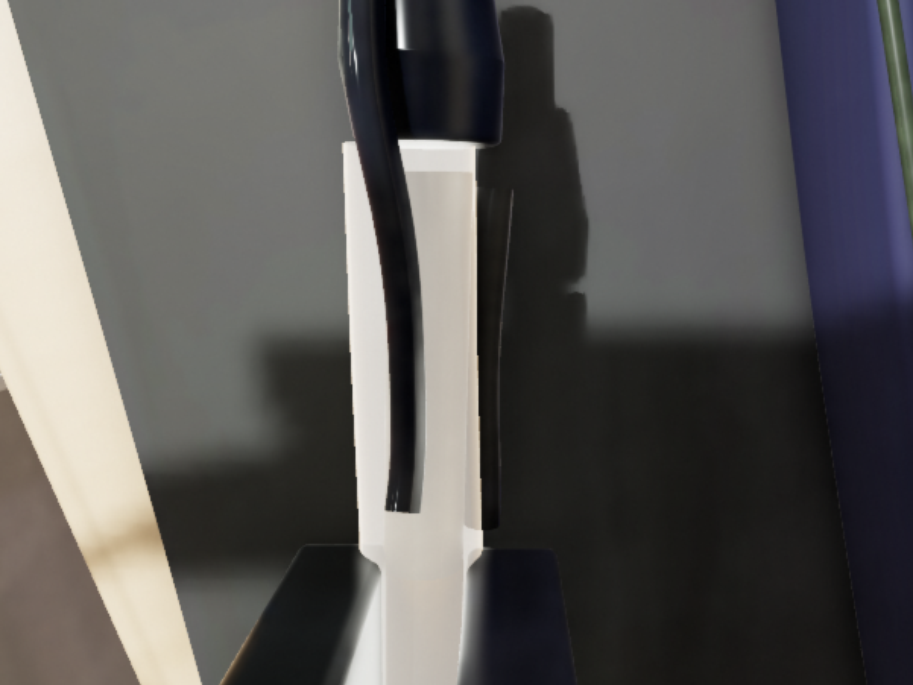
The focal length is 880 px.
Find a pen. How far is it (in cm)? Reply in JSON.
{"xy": [406, 304], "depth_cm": 5.9}
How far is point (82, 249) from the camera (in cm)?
10.0
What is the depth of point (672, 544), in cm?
10.5
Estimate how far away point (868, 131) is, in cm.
8.6
